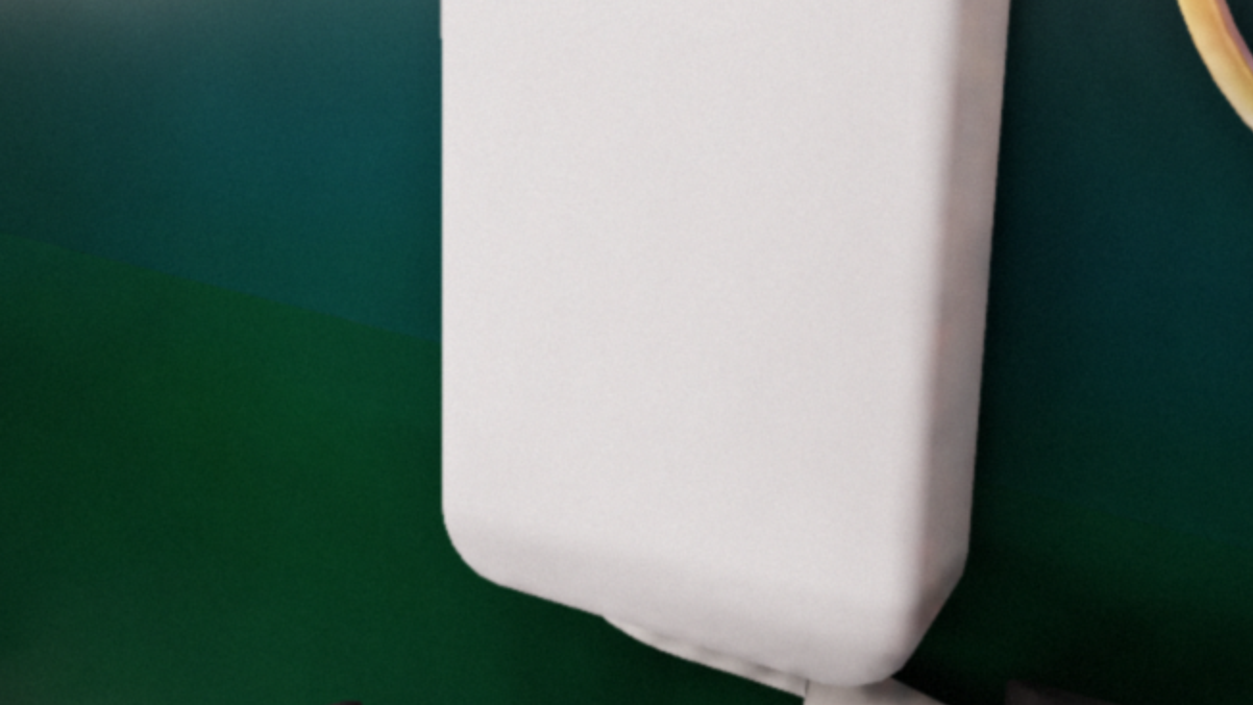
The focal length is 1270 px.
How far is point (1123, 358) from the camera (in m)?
0.162
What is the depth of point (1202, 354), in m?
0.157
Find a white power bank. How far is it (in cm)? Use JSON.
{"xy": [713, 47], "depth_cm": 14.9}
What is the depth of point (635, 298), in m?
0.159
